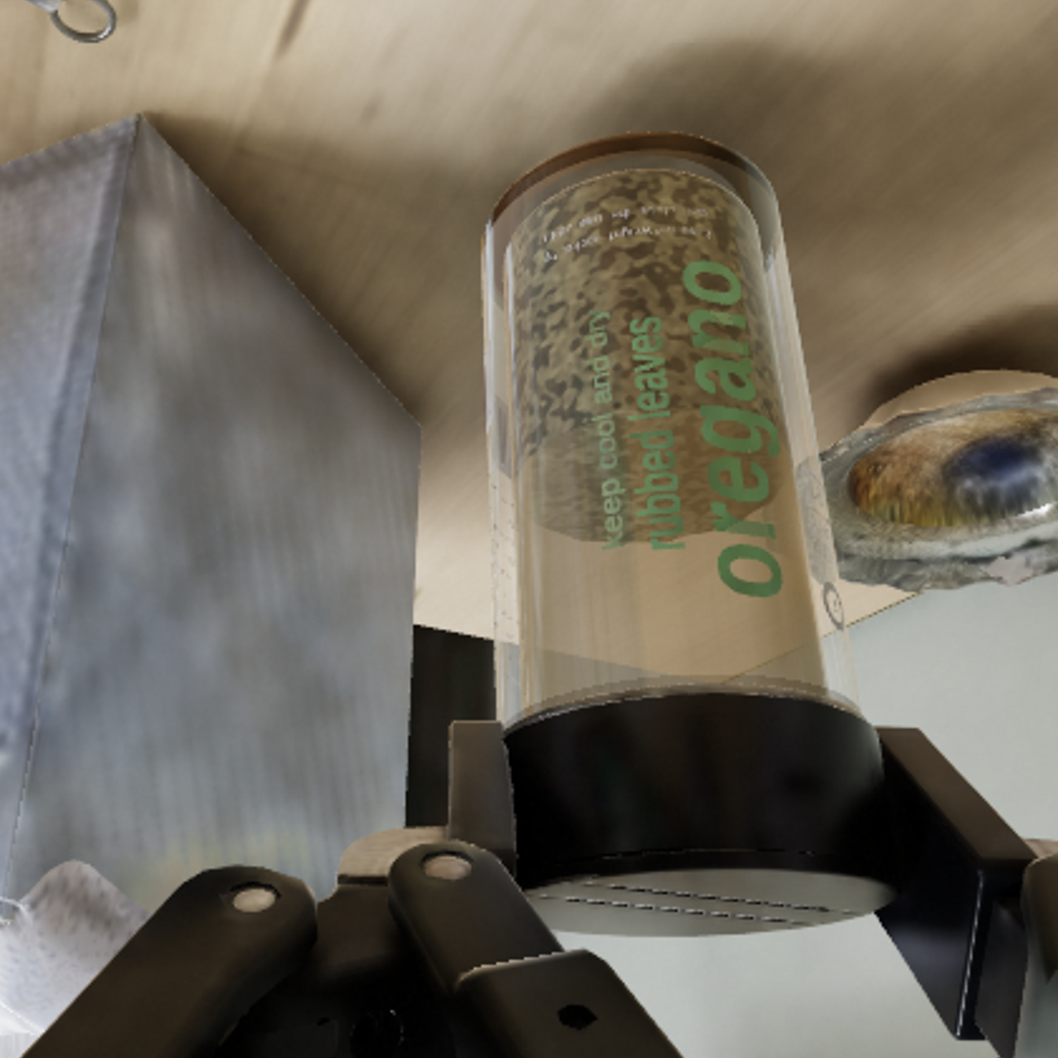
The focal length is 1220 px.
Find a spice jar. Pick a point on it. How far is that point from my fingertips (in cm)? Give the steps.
Where the fingertips would meet: at (671, 784), depth ≈ 16.5 cm
Spice jar: at (585, 364), depth ≈ 16.2 cm
Forward = object depth - fingertip depth = 16.2 - 16.5 = -0.3 cm
Right of the fingertips ≈ -1.2 cm
Down from the fingertips ≈ -5.6 cm
Total distance = √(forward² + right² + down²) = √((-0.3)² + (-1.2)² + (-5.6)²) = 5.7 cm
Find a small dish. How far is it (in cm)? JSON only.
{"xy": [908, 477], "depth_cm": 29.1}
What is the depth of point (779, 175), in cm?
21.0
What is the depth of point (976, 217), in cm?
21.6
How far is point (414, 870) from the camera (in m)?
0.117
